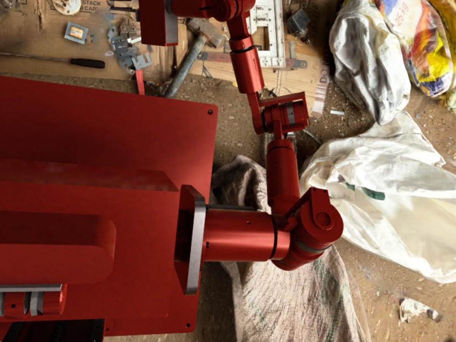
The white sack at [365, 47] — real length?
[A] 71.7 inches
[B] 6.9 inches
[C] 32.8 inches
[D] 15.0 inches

D

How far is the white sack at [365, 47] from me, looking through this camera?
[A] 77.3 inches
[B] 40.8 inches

B

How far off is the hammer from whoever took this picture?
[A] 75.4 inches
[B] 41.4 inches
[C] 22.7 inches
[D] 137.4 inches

B

